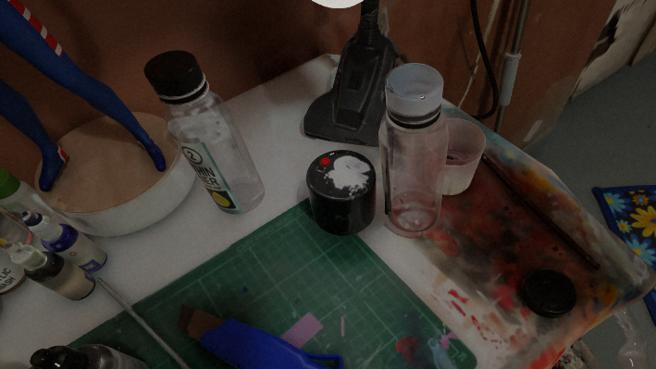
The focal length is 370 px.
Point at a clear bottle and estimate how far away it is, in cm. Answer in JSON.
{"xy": [421, 160], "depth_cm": 26.7}
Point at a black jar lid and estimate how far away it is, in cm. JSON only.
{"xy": [542, 297], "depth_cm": 29.9}
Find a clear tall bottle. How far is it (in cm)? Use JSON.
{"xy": [200, 140], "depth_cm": 28.0}
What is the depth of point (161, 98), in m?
0.260
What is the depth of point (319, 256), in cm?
33.6
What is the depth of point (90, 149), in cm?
36.3
